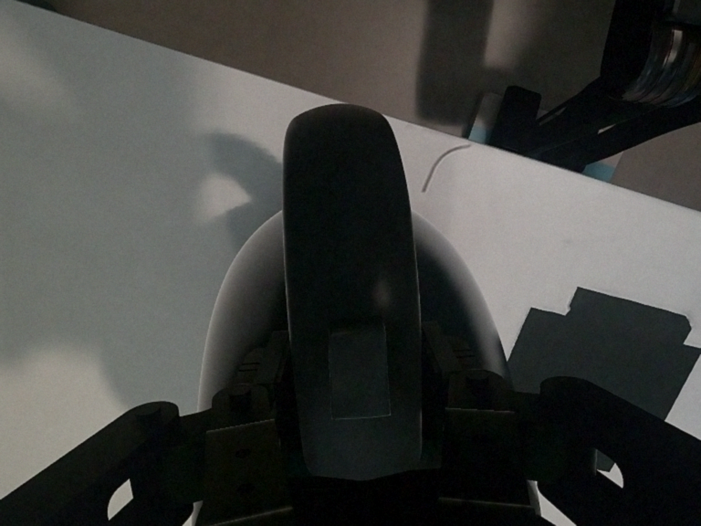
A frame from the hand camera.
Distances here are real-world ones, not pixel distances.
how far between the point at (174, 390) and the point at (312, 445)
29.0 cm
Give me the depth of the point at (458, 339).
14.8 cm
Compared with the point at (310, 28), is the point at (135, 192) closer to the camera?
yep
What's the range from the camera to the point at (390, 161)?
13.9 cm
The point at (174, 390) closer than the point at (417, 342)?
nope
